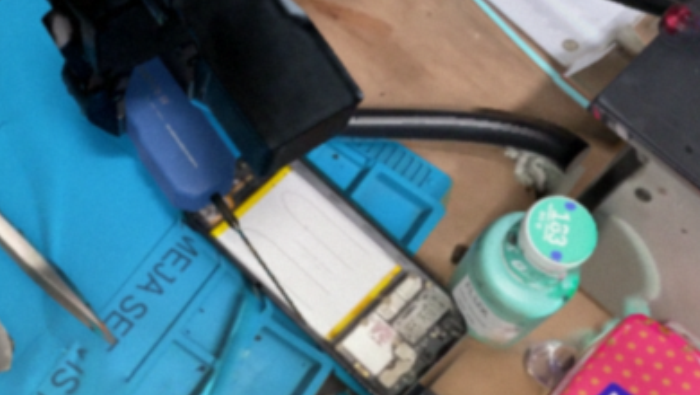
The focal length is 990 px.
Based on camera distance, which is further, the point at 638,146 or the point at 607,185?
the point at 607,185

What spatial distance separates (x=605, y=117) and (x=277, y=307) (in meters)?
0.217

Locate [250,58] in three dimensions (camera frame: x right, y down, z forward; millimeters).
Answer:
(-38, -53, 378)

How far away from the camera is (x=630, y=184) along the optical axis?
506 mm

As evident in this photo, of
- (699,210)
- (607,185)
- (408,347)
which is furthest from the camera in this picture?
(408,347)

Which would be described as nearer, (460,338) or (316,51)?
(316,51)

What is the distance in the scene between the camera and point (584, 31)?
667 millimetres

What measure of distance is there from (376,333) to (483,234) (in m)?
0.086

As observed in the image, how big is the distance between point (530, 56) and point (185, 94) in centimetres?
24.7

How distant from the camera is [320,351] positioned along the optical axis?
562 millimetres

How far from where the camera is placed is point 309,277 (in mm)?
572

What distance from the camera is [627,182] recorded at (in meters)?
0.507

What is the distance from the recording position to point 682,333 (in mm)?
565

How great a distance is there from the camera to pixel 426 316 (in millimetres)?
575

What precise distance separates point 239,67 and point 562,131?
0.277 m

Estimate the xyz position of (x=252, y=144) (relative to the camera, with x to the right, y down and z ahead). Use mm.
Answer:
(-37, -20, 378)

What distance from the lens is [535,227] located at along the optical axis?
49.8cm
